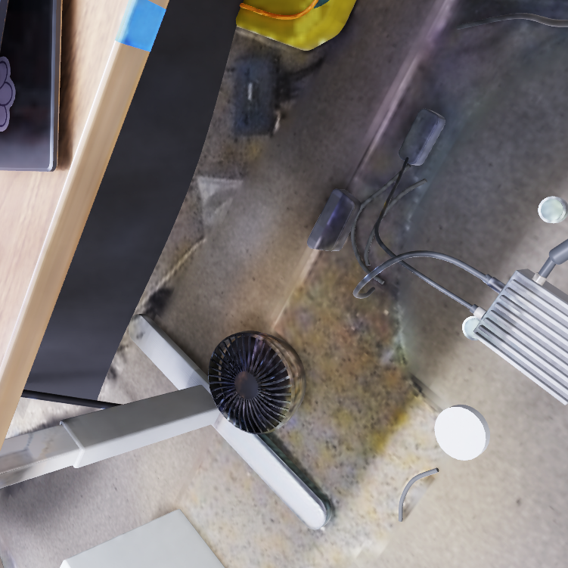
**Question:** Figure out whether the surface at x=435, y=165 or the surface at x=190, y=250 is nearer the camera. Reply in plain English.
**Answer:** The surface at x=435, y=165 is the nearer one.

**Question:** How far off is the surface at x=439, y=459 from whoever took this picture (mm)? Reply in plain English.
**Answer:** Roughly 1151mm from the viewpoint.

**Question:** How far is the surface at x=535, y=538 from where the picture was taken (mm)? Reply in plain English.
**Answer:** About 1058mm.

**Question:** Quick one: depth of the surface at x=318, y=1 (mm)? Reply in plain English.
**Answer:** It's about 1158mm away.

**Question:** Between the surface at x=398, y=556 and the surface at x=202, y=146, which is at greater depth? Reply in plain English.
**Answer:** The surface at x=202, y=146, it's more distant.

